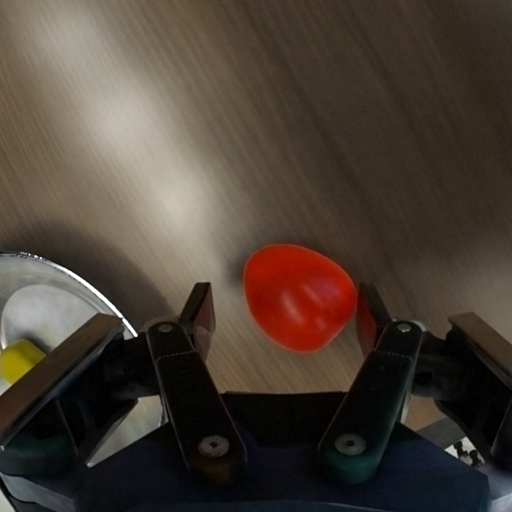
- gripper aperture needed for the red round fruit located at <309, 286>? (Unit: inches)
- The red round fruit located at <309, 286>: about 1.8 inches.
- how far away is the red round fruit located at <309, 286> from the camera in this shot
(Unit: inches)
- Roughly 5.9 inches from the viewpoint.
